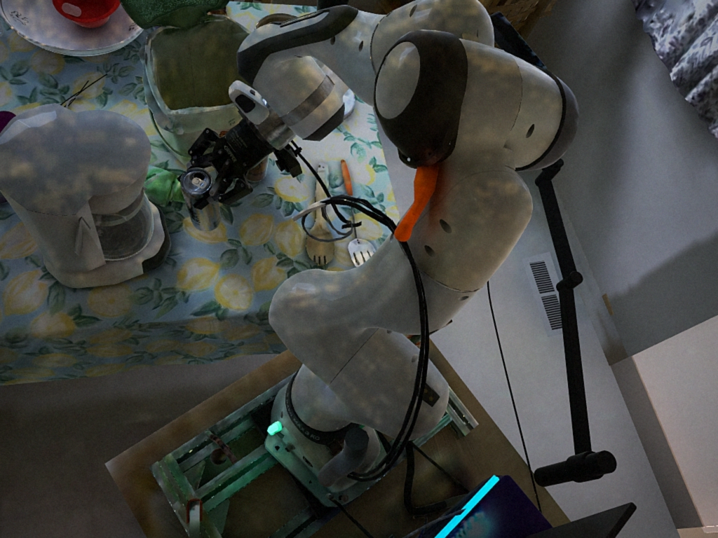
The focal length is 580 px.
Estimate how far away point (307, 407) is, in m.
0.81
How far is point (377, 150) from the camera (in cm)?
145.7
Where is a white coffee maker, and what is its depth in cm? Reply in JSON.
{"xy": [46, 162], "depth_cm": 88.0}
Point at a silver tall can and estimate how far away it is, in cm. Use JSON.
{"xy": [191, 182], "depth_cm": 101.7}
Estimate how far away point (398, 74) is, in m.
0.51
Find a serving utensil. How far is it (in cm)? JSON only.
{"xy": [328, 249], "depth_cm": 128.7}
